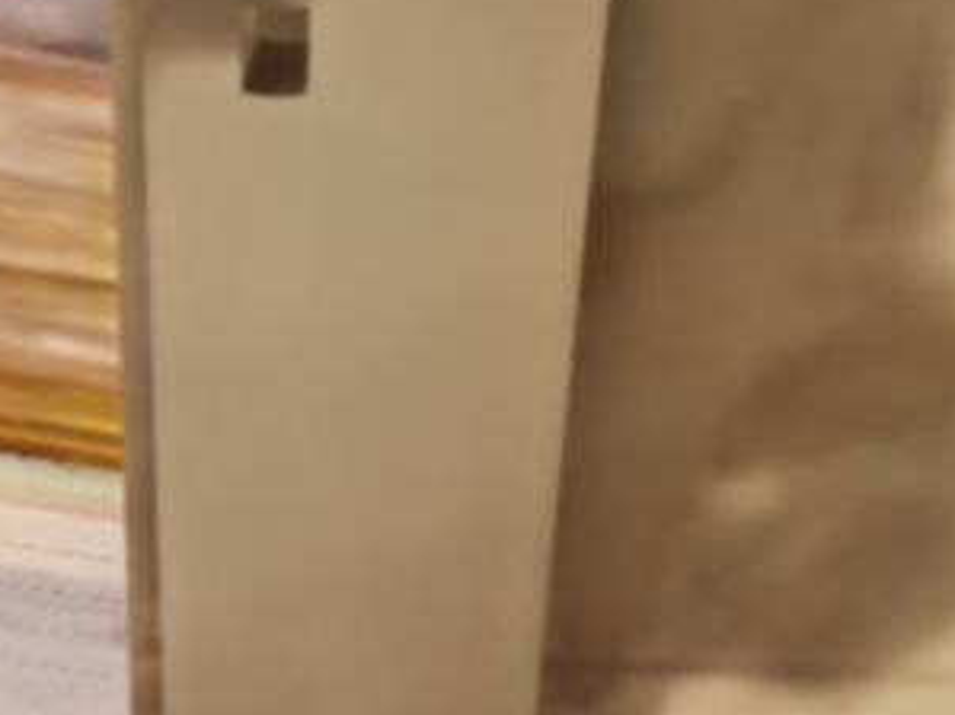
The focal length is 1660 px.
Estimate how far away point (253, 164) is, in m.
0.114
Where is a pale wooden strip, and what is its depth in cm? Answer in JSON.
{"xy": [372, 608], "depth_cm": 13.1}
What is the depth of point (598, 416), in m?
0.147
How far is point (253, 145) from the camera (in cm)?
11.3
